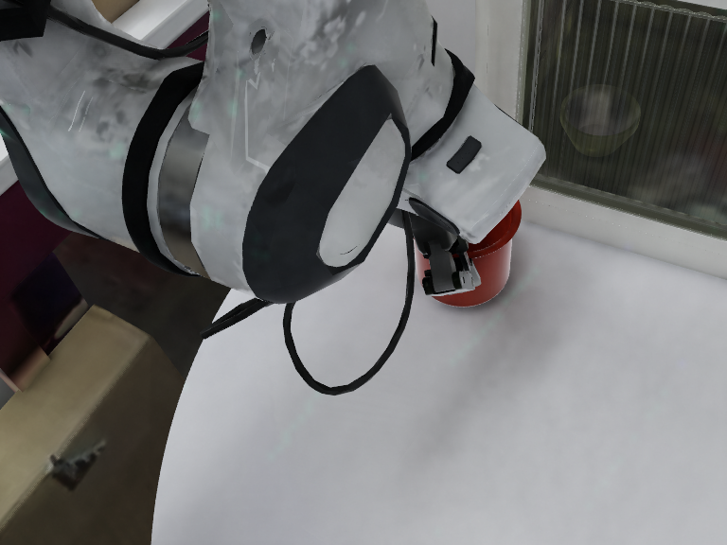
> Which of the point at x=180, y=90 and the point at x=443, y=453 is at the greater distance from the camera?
The point at x=443, y=453.
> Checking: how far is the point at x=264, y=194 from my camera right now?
Approx. 32.8 centimeters.
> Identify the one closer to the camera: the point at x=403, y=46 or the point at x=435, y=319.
The point at x=403, y=46.
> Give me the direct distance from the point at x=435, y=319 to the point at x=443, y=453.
Approx. 12.0 centimeters.
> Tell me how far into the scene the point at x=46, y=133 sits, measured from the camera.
Approx. 36.8 centimeters.
